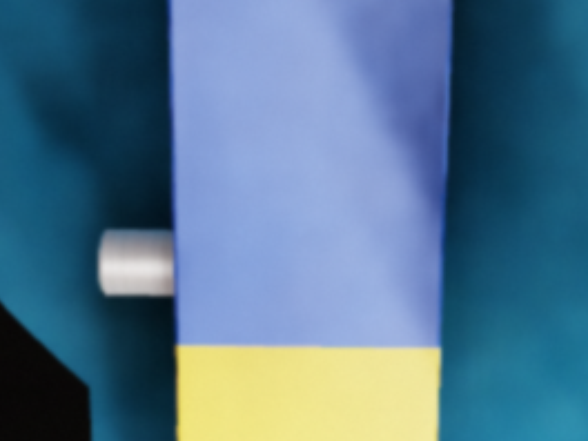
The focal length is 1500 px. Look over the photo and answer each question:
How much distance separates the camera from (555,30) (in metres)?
0.126

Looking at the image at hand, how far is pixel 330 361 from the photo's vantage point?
0.369 feet

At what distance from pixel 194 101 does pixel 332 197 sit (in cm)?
1.2

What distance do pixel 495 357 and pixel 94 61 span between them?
0.044 m

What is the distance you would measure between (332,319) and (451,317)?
0.024 metres

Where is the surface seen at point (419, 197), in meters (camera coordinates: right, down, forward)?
(0.009, -0.002, 0.109)

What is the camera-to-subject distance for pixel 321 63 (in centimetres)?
10.7

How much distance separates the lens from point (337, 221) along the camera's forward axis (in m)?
0.110

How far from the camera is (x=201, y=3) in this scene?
4.16 inches

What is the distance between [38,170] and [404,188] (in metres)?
0.037

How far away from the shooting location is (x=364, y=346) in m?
0.112

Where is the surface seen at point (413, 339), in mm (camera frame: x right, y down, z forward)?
(9, 9, 112)

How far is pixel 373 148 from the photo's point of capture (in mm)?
108

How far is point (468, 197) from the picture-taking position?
130 millimetres

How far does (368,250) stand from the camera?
11.0cm

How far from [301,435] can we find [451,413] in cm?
2.5

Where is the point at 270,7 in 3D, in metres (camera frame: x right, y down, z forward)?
(-0.002, -0.015, 0.106)
